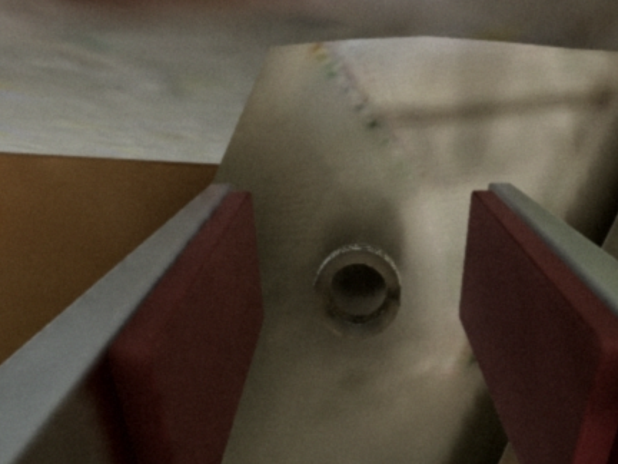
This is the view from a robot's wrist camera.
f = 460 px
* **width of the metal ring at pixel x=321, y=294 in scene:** 2 centimeters
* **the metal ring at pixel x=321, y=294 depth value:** 9 centimeters
